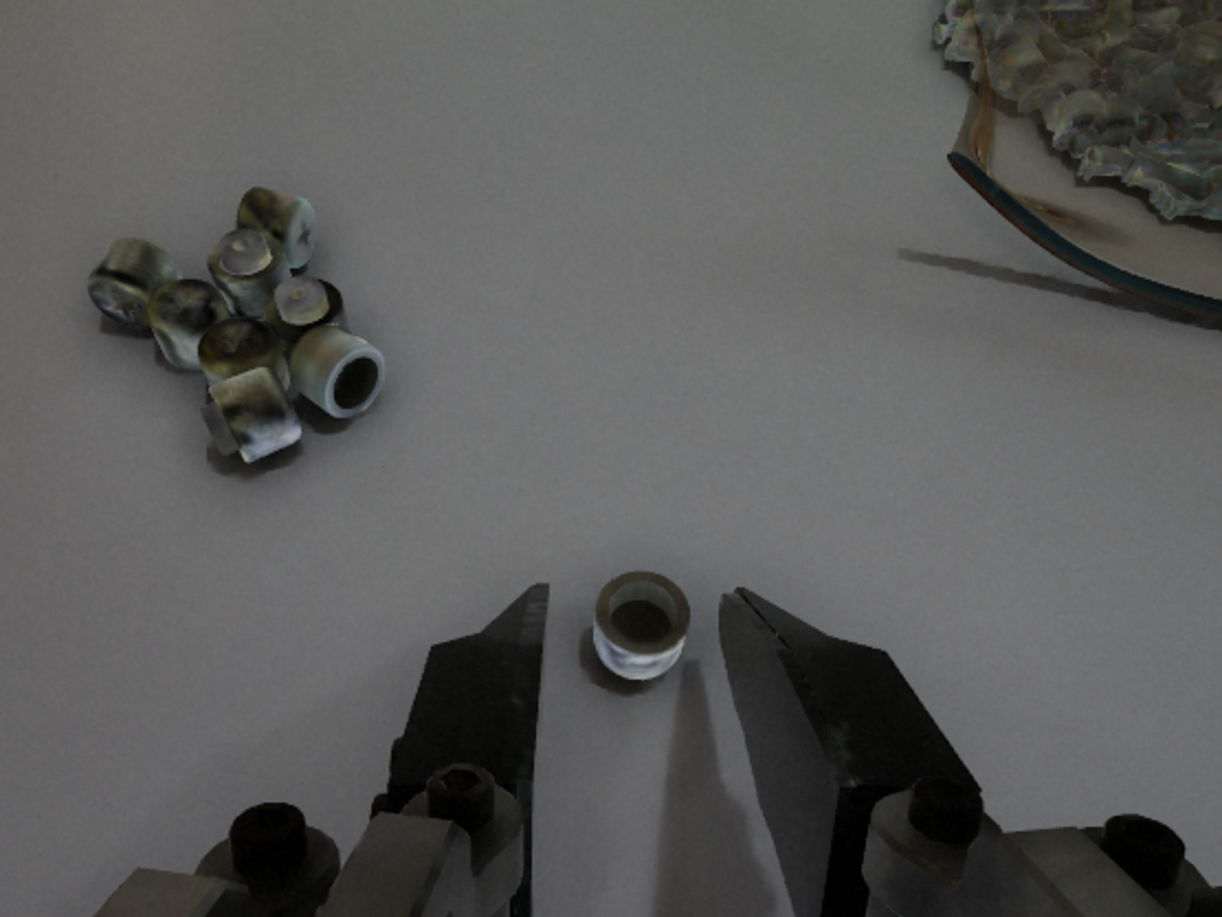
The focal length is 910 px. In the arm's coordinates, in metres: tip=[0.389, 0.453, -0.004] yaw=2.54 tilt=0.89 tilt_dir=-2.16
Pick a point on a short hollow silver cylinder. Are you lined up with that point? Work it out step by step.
Short hollow silver cylinder: pixel (647, 614)
Going straight down, the gripper lands at: (630, 635)
Error right in the image ≈ 0.002 m
Error up in the image ≈ 0.004 m
Image right, in the arm's axes = (cos(yaw), sin(yaw)) = (cos(2.54), sin(2.54)) = (-0.824, 0.566)
Image up, in the arm's axes = (-sin(yaw), cos(yaw)) = (-0.566, -0.824)
Move = error right × image right + error up × image up = 0.002 × (-0.824, 0.566) + 0.004 × (-0.566, -0.824) = (-0.004, -0.002) m
Goal = tip + move = (0.389, 0.453) + (-0.004, -0.002) = (0.385, 0.451) m
Distance to move = √((-0.004)² + (-0.002)²) = 0.004 m
Lined up (within 0.02 m)? 0.004 < 0.02, so yes
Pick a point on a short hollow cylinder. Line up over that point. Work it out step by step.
Short hollow cylinder: pixel (326, 370)
Going straight down, the gripper lands at: (630, 635)
Error right in the image ≈ -0.054 m
Error up in the image ≈ 0.048 m
Image right, in the arm's axes = (cos(yaw), sin(yaw)) = (cos(2.54), sin(2.54)) = (-0.824, 0.566)
Image up, in the arm's axes = (-sin(yaw), cos(yaw)) = (-0.566, -0.824)
Move = error right × image right + error up × image up = -0.054 × (-0.824, 0.566) + 0.048 × (-0.566, -0.824) = (0.017, -0.070) m
Goal = tip + move = (0.389, 0.453) + (0.017, -0.070) = (0.406, 0.383) m
Distance to move = √(0.017² + (-0.070)²) = 0.072 m
Lined up to begin with (within 0.02 m)? 0.072 ≥ 0.02, so no
